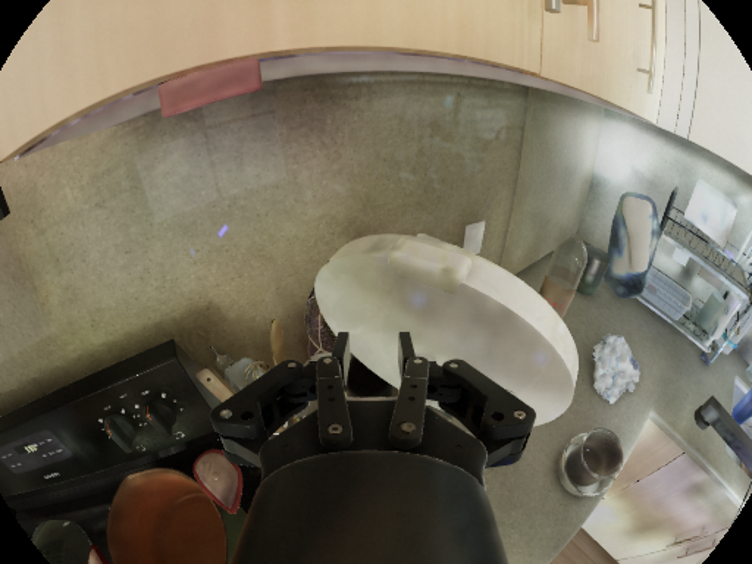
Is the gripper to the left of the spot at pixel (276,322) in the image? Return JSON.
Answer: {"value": false}
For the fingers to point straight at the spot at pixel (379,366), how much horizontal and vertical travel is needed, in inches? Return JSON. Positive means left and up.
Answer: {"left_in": -0.2, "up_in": -3.7}
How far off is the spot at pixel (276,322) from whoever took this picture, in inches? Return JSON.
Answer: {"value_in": 16.4}
